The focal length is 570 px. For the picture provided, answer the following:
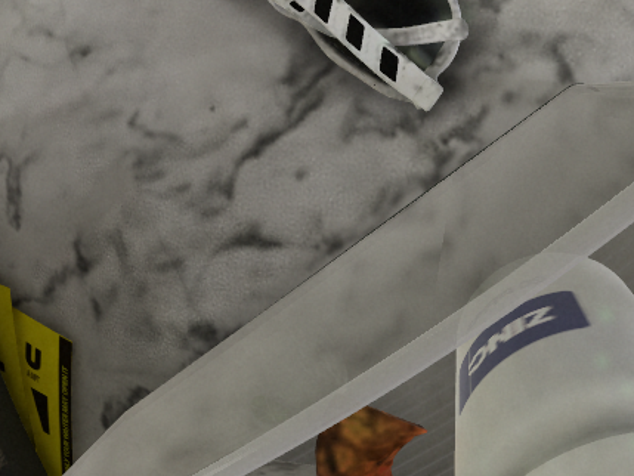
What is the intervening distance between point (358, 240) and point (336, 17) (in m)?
0.078

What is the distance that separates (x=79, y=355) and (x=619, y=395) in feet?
0.775

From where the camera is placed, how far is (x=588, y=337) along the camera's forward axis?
9.1 centimetres

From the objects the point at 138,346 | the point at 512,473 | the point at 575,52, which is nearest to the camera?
the point at 512,473

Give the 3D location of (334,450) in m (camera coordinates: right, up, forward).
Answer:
(0.003, -0.072, 0.185)

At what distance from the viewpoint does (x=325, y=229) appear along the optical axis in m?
0.203

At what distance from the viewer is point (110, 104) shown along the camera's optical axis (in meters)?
0.213

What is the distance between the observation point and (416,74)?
16.0cm

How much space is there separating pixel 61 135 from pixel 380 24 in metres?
0.140

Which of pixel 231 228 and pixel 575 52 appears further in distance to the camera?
pixel 231 228

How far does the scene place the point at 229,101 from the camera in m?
0.200

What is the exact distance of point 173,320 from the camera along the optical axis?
0.230 metres

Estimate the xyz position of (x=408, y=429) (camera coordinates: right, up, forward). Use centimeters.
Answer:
(2.8, -6.5, 18.3)

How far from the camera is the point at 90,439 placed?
0.264 m

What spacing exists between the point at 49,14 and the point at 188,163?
0.299 feet

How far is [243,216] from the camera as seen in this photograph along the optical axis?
210 millimetres
